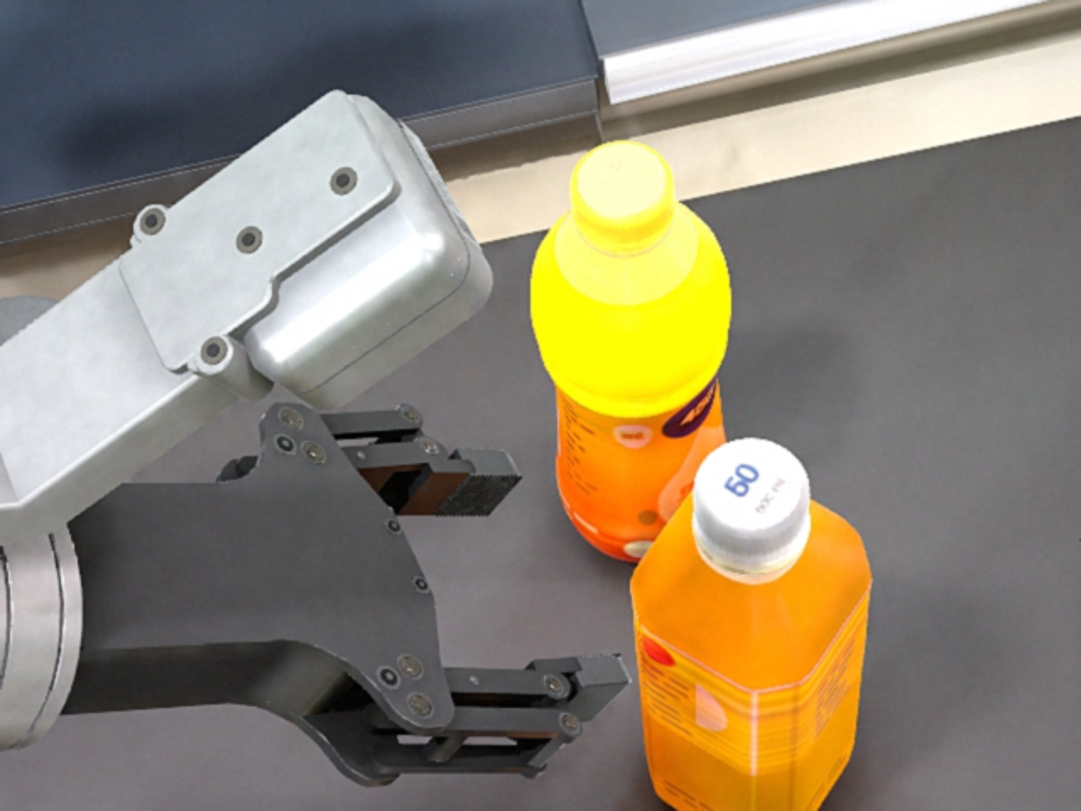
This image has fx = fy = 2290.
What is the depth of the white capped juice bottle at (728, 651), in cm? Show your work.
Actual size ≈ 7.3 cm
Opposite edges: (637, 651), (864, 651)
Size in pixels = 864 − 637 = 227 px
Distance from the camera = focal length × actual size ÷ size in pixels = 2290 × 7.3 ÷ 227 = 73.6 cm
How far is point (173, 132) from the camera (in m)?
1.787
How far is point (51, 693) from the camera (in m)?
0.451
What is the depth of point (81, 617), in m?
0.451
